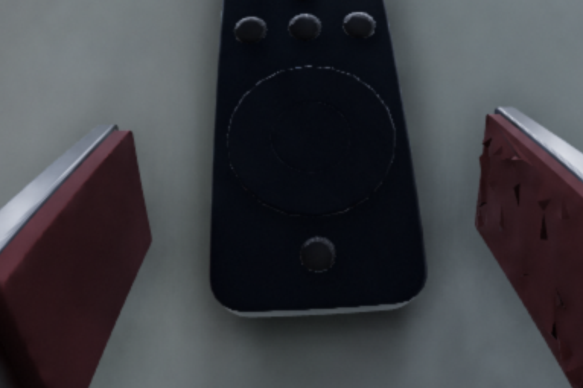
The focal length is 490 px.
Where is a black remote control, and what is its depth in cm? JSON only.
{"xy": [285, 244], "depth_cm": 8.0}
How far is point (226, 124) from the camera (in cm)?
9.1
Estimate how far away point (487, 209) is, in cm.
7.7
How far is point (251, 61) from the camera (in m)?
0.10
